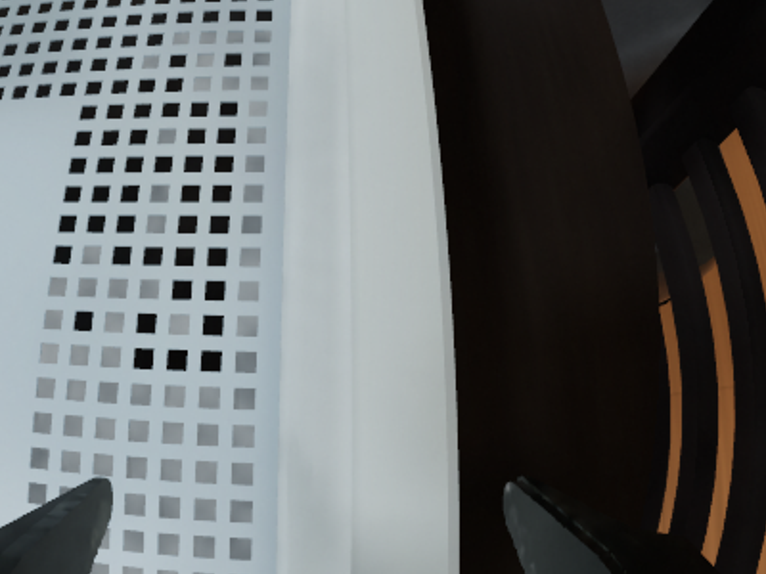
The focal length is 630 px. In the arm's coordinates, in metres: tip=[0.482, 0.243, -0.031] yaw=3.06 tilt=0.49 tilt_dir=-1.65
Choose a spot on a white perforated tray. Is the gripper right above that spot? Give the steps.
White perforated tray: at (330, 205)
Where the gripper would land: (308, 491)
Error right in the image ≈ 0.005 m
Error up in the image ≈ 0.060 m
Image right, in the arm's axes = (cos(yaw), sin(yaw)) = (cos(3.06), sin(3.06)) = (-0.997, 0.082)
Image up, in the arm's axes = (-sin(yaw), cos(yaw)) = (-0.082, -0.997)
Move = error right * image right + error up * image up = 0.005 * (-0.997, 0.082) + 0.060 * (-0.082, -0.997) = (-0.010, -0.059) m
Target = tip + move = (0.482, 0.243) + (-0.010, -0.059) = (0.472, 0.184) m
Length of the move = sqrt((-0.010)^2 + (-0.059)^2) = 0.060 m
Lined up (within 0.02 m)? 0.060 >= 0.02, so no
